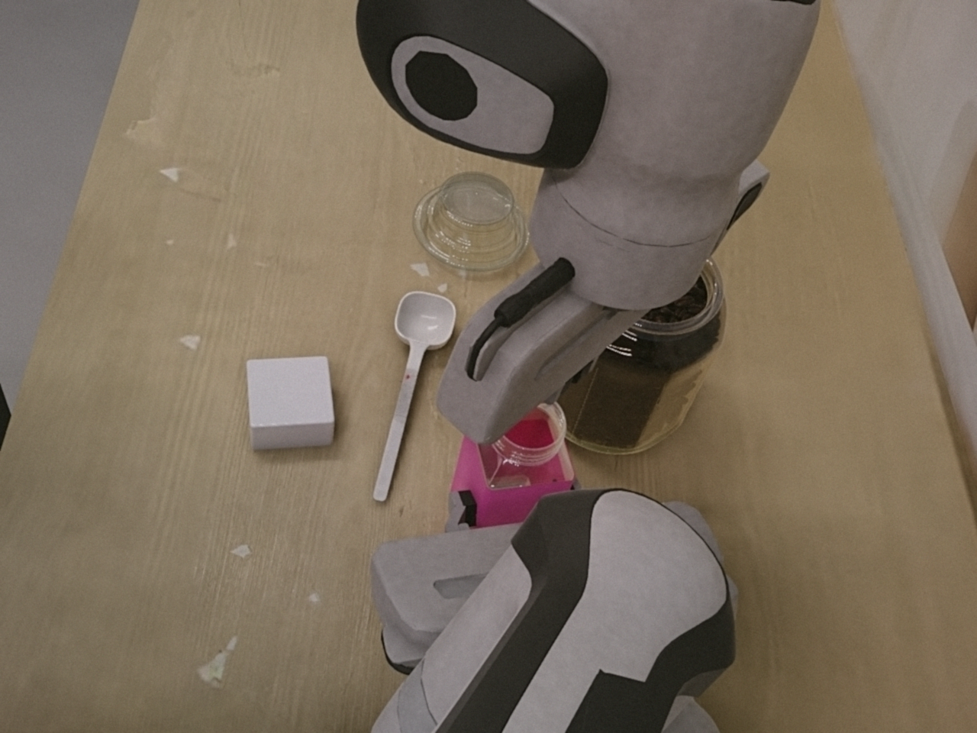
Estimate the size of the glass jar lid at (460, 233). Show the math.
Actual span ≈ 8.1 cm
Opposite edges: (429, 255), (515, 197)
Span in the image = √((515 - 429)² + (255 - 197)²) = 104 px
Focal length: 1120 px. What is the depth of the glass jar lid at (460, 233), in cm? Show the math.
Depth = focal length × actual span / span in the image = 1120 × 8.1 / 104 = 87.2 cm
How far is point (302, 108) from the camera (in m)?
0.971
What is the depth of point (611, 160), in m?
0.461
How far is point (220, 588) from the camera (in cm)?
70.2
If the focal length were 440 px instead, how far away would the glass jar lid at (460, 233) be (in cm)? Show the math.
Depth = focal length × actual span / span in the image = 440 × 8.1 / 104 = 34.3 cm
